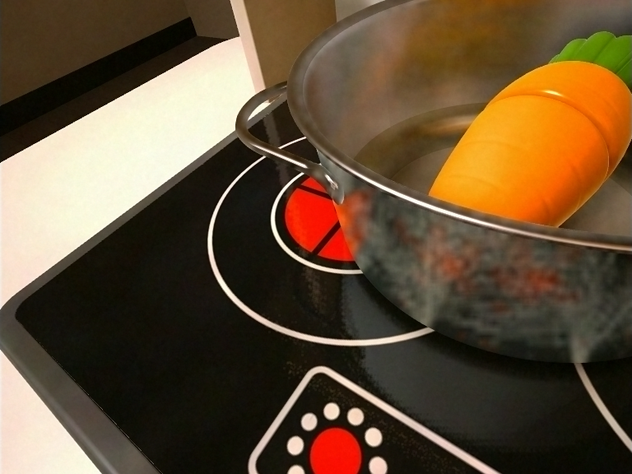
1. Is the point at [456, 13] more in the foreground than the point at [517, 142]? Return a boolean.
False
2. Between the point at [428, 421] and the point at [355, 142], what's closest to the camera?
The point at [428, 421]
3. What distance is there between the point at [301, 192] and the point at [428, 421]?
88mm
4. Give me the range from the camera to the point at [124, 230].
139mm
